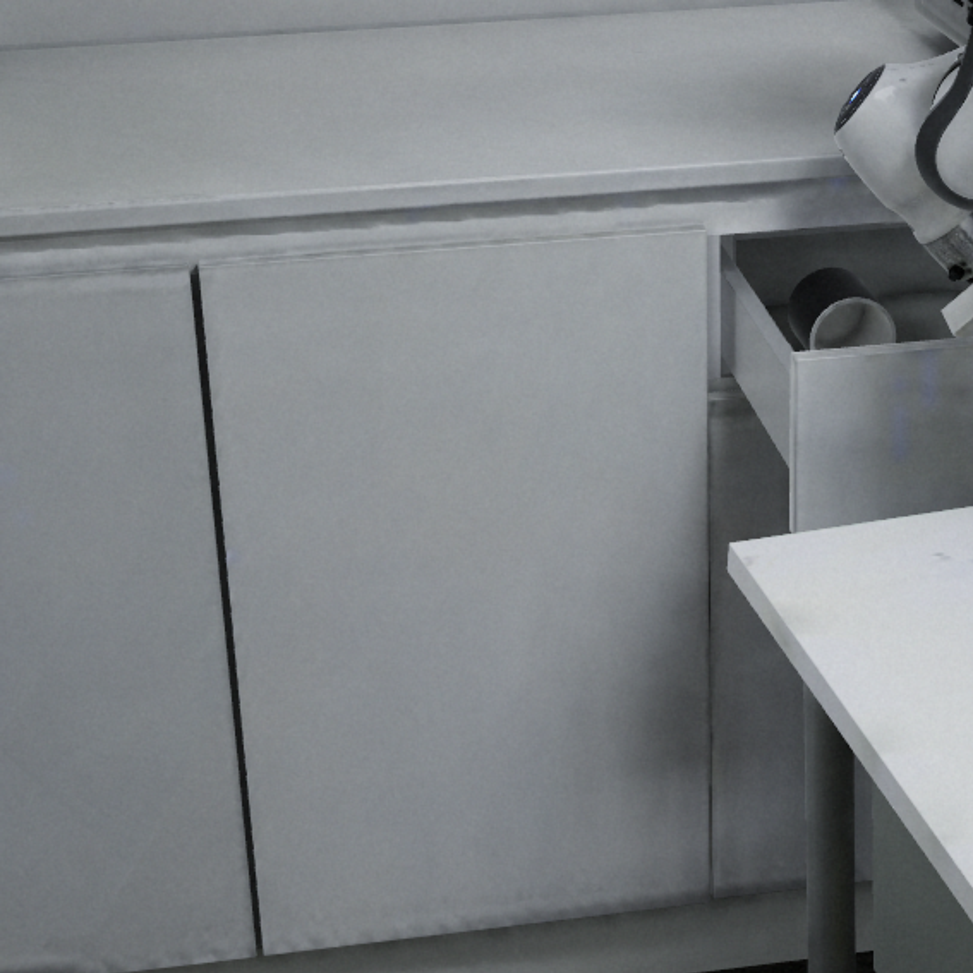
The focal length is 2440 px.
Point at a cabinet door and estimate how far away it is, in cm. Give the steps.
Pixel: (414, 620)
Endpoints: (230, 608), (708, 573)
Span in the image = √((708 - 230)² + (608 - 573)²) = 479 px
Actual span ≈ 44.8 cm
Distance = focal length × actual span / span in the image = 2440 × 44.8 / 479 = 228.2 cm
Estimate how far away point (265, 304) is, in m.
2.123
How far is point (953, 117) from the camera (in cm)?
187.1
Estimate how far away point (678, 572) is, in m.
2.308
